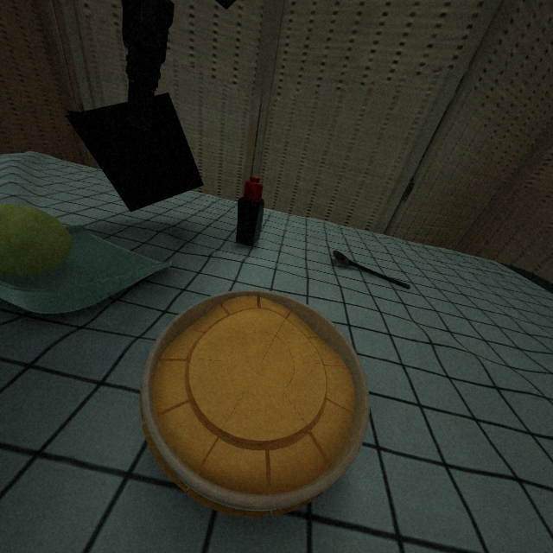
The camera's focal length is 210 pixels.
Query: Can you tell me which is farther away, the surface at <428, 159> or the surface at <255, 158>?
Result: surface at <255, 158>
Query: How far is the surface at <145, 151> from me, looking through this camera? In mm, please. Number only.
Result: 246
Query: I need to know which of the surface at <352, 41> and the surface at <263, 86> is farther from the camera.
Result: surface at <263, 86>
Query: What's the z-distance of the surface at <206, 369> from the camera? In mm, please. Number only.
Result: 108
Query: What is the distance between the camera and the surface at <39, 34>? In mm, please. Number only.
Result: 735
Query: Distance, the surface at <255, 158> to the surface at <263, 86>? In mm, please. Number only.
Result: 186
